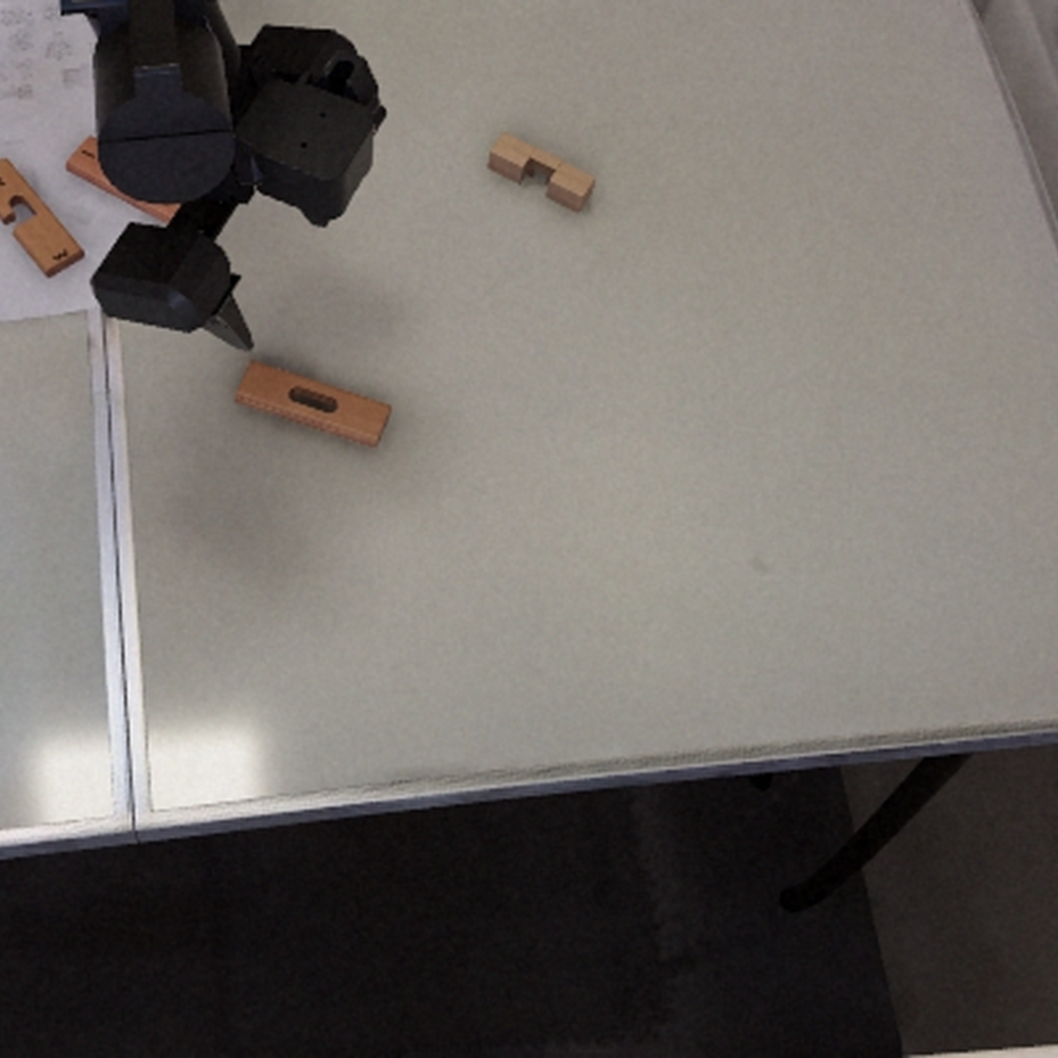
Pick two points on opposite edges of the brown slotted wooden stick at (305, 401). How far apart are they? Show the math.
Physical span: about 9.0 cm
Opposite edges: (243, 380), (385, 428)
Apparent span = sqrt((385 - 243)^2 + (428 - 380)^2) = 150 px
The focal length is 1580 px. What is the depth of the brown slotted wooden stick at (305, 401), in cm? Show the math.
Depth = focal length * physical span / apparent span = 1580 * 9.0 / 150 = 94.8 cm
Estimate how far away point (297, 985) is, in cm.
148.4
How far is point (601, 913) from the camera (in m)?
1.513
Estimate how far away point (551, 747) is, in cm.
85.5
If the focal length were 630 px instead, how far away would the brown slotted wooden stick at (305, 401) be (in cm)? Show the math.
Depth = focal length * physical span / apparent span = 630 * 9.0 / 150 = 37.8 cm
